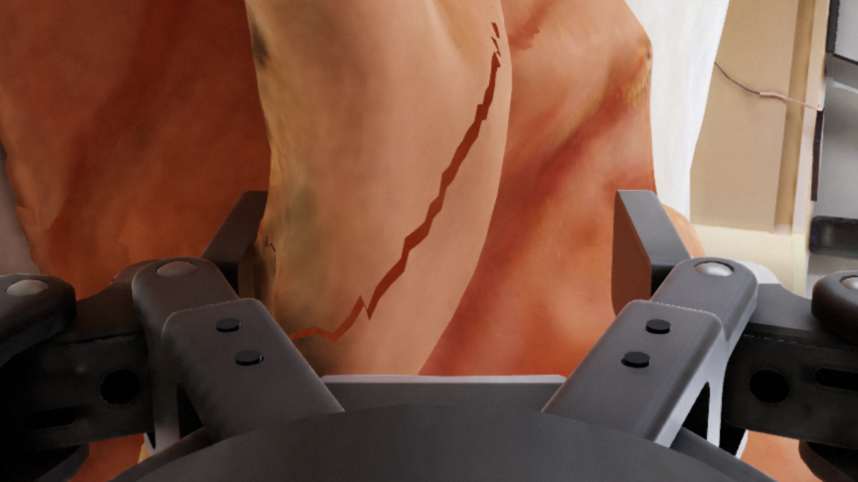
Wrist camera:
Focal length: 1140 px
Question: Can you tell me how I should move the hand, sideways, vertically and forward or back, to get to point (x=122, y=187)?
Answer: Left: 0.062 m, up: 0.006 m, forward: 0.009 m

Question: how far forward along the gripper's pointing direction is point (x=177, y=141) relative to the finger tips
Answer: 0.014 m

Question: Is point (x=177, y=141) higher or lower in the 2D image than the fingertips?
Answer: Higher

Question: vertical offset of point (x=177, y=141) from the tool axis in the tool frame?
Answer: Up: 0.013 m

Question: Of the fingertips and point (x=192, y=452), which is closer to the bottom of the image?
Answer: Point (x=192, y=452)

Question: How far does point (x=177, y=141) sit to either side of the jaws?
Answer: Left: 0.052 m

